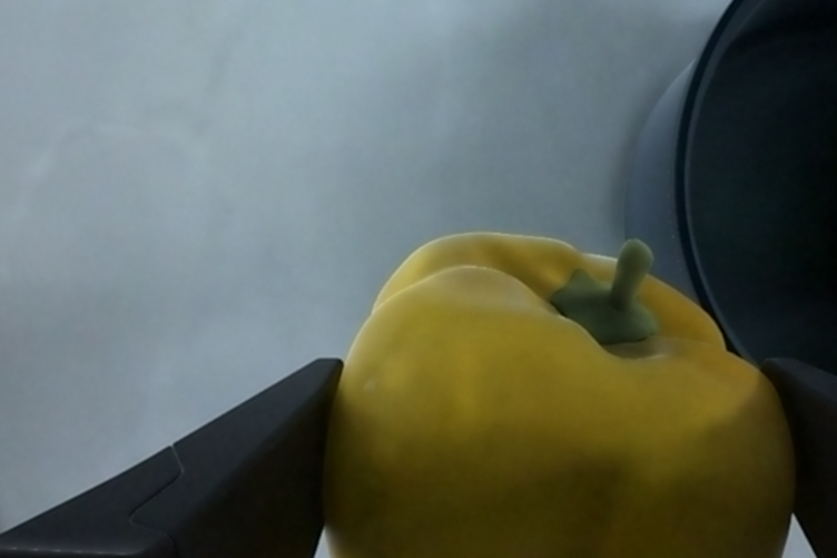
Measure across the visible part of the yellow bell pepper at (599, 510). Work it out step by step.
True size ≈ 6.1 cm
Edge pixels: (322, 499), (791, 518)
Size in the image = √((791 − 322)² + (518 − 499)²) = 469 px
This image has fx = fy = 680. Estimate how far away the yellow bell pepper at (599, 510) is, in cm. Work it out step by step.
Depth = focal length × true size / size in the image = 680 × 6.1 / 469 = 8.8 cm
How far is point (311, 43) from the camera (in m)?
0.27
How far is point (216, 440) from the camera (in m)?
0.08
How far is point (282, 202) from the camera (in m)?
0.27
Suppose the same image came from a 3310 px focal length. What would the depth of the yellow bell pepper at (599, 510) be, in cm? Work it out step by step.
Depth = focal length × true size / size in the image = 3310 × 6.1 / 469 = 43.1 cm
